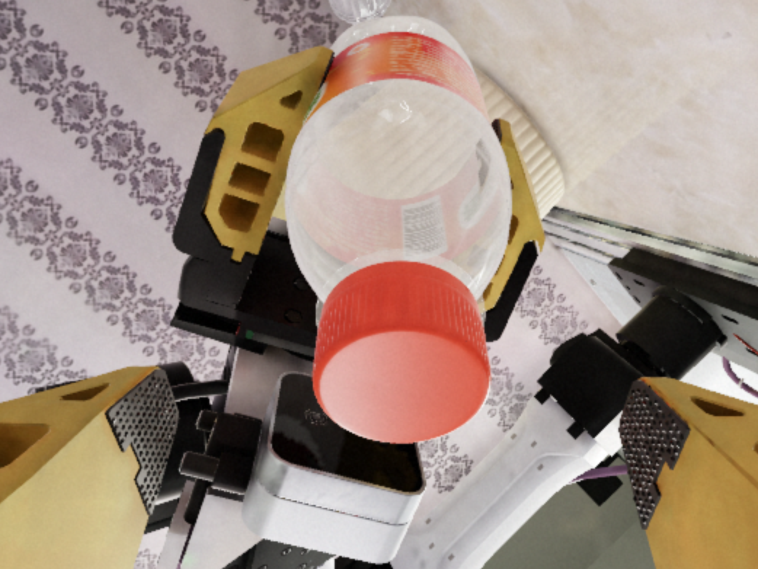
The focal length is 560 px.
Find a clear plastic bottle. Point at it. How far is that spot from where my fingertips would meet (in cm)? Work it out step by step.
Where the fingertips would meet: pixel (398, 393), depth ≈ 9.8 cm
Clear plastic bottle: pixel (416, 184), depth ≈ 10.8 cm
Forward = object depth − fingertip depth = 10.8 − 9.8 = 1.0 cm
Right of the fingertips ≈ 0.4 cm
Down from the fingertips ≈ -3.8 cm
Straight-line distance = √(forward² + right² + down²) = √(1.0² + 0.4² + (-3.8)²) = 3.9 cm
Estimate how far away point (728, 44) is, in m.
0.26
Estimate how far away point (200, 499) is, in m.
0.15
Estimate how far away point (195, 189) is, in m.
0.16
